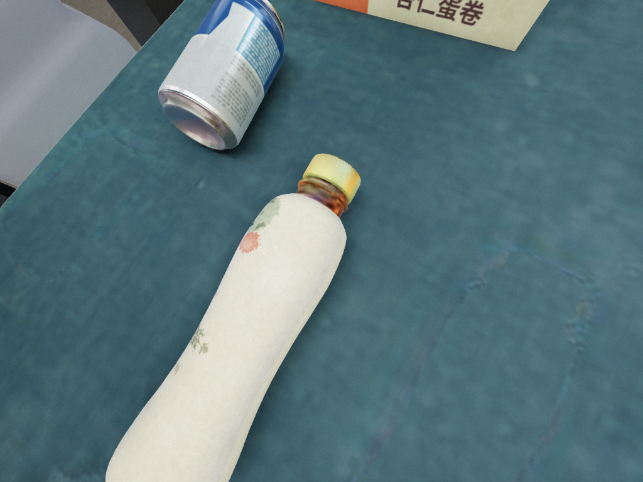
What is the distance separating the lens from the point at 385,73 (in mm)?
248

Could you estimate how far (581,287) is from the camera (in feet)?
0.621

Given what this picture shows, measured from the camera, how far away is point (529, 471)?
0.540 ft

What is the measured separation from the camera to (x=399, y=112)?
0.236 metres

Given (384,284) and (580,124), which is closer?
(384,284)

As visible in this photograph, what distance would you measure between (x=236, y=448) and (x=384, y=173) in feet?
0.703

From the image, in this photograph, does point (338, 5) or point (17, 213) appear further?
point (338, 5)

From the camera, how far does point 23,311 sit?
213 mm

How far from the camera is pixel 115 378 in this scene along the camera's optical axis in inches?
7.68

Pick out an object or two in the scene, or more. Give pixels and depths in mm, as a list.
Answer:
- white bottle (180, 418): 129 mm

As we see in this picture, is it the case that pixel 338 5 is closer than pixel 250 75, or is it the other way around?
pixel 250 75

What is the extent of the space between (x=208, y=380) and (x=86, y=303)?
0.509ft

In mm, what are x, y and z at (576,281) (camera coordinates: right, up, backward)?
(187, -30, -191)

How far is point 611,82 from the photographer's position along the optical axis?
22.9 cm

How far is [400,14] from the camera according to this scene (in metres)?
0.256

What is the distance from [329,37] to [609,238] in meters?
0.301

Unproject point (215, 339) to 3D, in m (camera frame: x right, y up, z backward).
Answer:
(-0.057, -0.053, -0.139)

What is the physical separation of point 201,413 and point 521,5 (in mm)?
369
